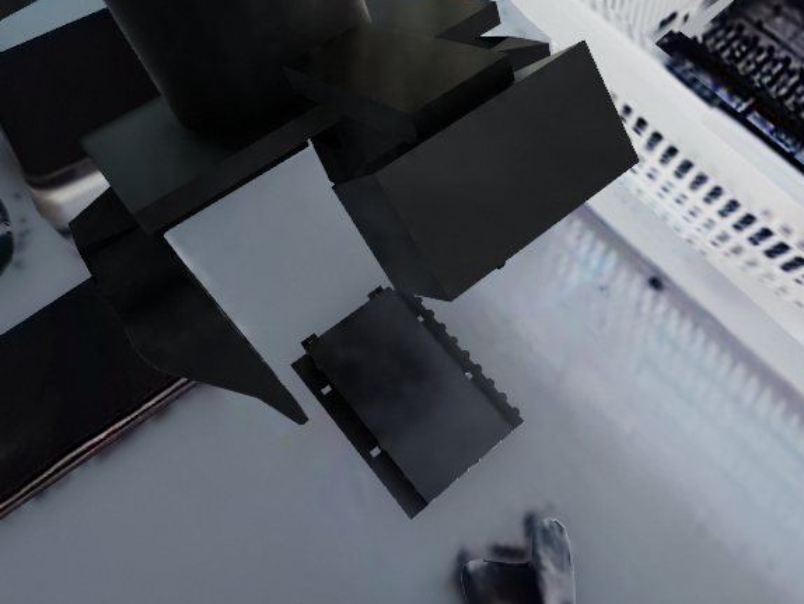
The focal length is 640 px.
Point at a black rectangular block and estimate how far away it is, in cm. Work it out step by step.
Position in the image: (413, 369)
Opposite edges: (340, 321), (469, 469)
Apparent size = √((469 - 340)² + (469 - 321)²) = 196 px
Real size ≈ 9.0 cm
Depth = focal length × real size / apparent size = 640 × 9.0 / 196 = 29.4 cm
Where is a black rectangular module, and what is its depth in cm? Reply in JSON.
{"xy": [769, 27], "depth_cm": 39.1}
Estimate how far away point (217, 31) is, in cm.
13.6
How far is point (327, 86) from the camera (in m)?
0.117
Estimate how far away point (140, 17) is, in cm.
13.7
